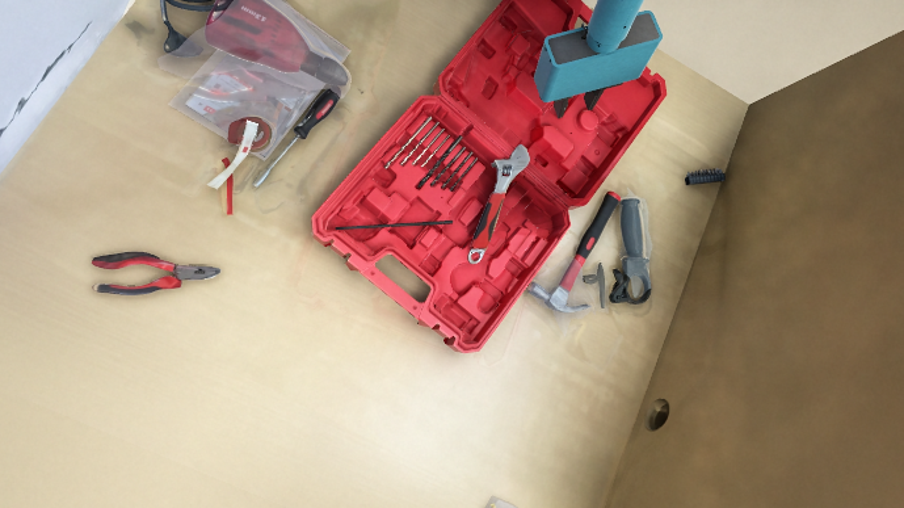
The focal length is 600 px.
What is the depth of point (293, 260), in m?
0.874
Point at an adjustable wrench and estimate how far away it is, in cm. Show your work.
Location: (486, 226)
Endpoints: (471, 244), (519, 144)
Span in pixels = sqrt((519 - 471)^2 + (244 - 144)^2) = 111 px
Physical span: about 16.8 cm
Depth = focal length * physical span / span in pixels = 600 * 16.8 / 111 = 90.8 cm
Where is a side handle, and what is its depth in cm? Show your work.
Location: (636, 236)
Endpoints: (629, 302), (641, 198)
Span in pixels = sqrt((641 - 629)^2 + (302 - 198)^2) = 105 px
Physical span: about 17.2 cm
Depth = focal length * physical span / span in pixels = 600 * 17.2 / 105 = 98.3 cm
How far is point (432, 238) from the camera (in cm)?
89.2
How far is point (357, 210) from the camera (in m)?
0.890
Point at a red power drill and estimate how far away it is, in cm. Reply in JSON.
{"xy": [280, 26], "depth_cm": 83.8}
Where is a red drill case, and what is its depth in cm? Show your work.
Location: (568, 171)
Endpoints: (418, 98), (569, 217)
Span in pixels = sqrt((569 - 418)^2 + (217 - 98)^2) = 192 px
Physical span: about 29.2 cm
Depth = focal length * physical span / span in pixels = 600 * 29.2 / 192 = 91.2 cm
